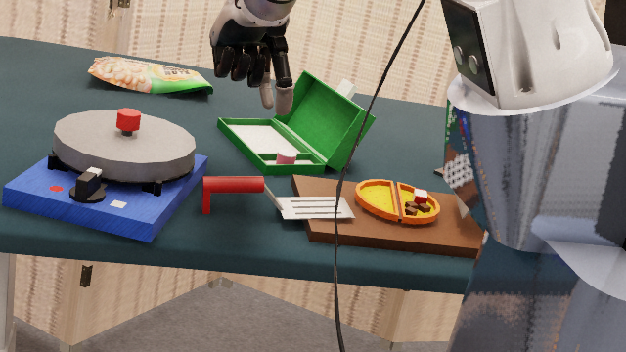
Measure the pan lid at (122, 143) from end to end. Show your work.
Physical size ≈ 15.6 cm
Endpoints: (52, 137), (195, 150)
Size in the image = sqrt((195 - 52)^2 + (150 - 137)^2) = 144 px
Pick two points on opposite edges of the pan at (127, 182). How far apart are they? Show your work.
Physical size ≈ 5.6 cm
Endpoints: (100, 180), (154, 183)
Size in the image = sqrt((154 - 100)^2 + (183 - 180)^2) = 54 px
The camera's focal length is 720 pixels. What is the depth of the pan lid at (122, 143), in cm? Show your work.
Depth = focal length * physical size / size in the image = 720 * 15.6 / 144 = 78.0 cm
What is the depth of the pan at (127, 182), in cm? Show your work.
Depth = focal length * physical size / size in the image = 720 * 5.6 / 54 = 74.7 cm
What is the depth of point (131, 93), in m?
1.155
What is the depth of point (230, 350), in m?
1.800
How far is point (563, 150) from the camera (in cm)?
48.2
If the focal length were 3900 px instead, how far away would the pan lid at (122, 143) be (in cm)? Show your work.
Depth = focal length * physical size / size in the image = 3900 * 15.6 / 144 = 422.5 cm
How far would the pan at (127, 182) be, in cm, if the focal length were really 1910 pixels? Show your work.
Depth = focal length * physical size / size in the image = 1910 * 5.6 / 54 = 198.1 cm
